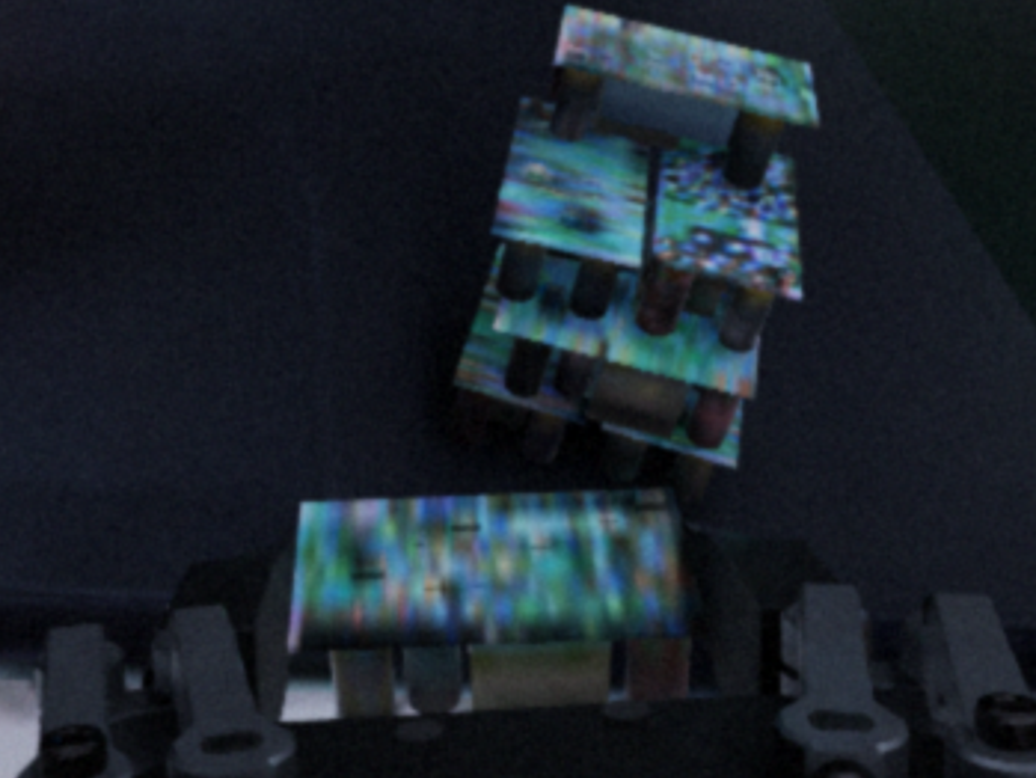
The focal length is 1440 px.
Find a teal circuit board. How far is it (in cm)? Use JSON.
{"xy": [518, 550], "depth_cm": 22.4}
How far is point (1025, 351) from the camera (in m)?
0.436
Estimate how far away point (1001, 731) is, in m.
0.115
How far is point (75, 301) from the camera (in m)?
0.385
